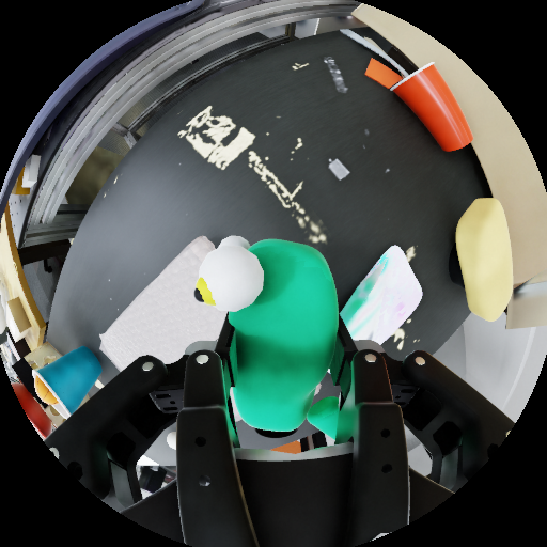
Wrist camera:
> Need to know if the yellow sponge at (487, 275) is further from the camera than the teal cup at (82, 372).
no
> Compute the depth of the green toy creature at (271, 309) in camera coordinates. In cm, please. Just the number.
7.5
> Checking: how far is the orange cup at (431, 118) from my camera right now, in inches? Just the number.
4.7
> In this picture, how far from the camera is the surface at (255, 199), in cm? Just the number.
17.6
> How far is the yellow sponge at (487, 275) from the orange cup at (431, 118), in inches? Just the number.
7.2
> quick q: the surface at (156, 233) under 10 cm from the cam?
no
